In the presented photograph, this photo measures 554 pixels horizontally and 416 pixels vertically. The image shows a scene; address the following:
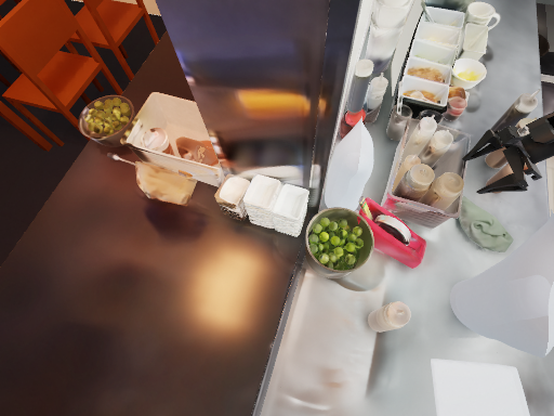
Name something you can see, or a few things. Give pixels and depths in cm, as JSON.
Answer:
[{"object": "tall dark squeeze bottle", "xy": [357, 104], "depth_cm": 83.7}, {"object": "white mug", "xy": [477, 13], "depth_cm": 109.0}]

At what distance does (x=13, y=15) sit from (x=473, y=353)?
2.014 m

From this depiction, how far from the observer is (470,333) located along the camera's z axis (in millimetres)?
703

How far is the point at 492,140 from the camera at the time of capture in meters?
0.607

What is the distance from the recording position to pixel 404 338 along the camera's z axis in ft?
2.307

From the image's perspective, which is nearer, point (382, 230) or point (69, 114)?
point (382, 230)

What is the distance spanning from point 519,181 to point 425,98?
1.582 ft

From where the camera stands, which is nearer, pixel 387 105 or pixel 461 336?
pixel 461 336

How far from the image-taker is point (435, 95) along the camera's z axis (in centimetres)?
94.3

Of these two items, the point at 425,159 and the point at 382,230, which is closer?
the point at 382,230

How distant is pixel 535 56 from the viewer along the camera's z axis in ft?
3.520

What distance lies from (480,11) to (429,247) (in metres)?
0.921

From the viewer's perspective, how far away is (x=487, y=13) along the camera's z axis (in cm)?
106.9

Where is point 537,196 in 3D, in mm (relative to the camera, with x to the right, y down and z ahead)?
(729, -32, 843)

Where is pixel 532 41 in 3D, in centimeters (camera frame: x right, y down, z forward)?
(94.0, -61.0, 110.6)

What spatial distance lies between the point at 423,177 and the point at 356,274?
0.286 meters

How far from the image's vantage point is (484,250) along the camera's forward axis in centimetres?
78.4

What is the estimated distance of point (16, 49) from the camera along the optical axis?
1310mm
